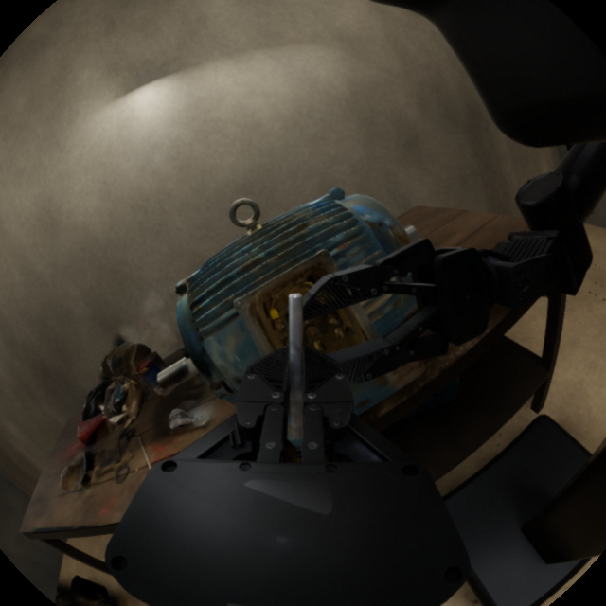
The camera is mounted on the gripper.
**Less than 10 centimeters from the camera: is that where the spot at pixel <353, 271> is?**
no

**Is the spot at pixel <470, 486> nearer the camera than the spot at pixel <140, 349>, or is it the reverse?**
spot at pixel <470, 486>

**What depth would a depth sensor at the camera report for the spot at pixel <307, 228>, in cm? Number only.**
37.2

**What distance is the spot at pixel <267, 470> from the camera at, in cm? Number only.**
6.4

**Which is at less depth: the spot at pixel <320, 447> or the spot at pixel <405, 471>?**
spot at pixel <405, 471>

